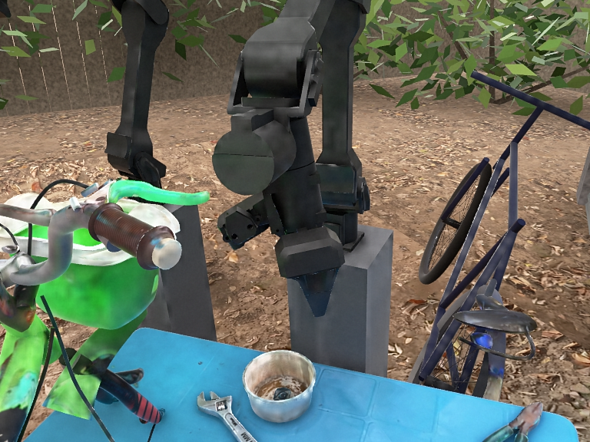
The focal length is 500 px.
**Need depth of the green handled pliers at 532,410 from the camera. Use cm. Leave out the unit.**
71.8

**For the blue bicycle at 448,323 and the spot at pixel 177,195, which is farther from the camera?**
blue bicycle at 448,323

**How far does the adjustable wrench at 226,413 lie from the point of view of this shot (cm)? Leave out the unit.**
73.6

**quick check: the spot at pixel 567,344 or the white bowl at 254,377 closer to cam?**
white bowl at 254,377

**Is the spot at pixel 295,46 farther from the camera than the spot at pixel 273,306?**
no

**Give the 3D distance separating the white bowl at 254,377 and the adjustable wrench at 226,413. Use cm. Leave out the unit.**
7.3

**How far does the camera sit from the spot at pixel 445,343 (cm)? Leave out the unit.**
126.9

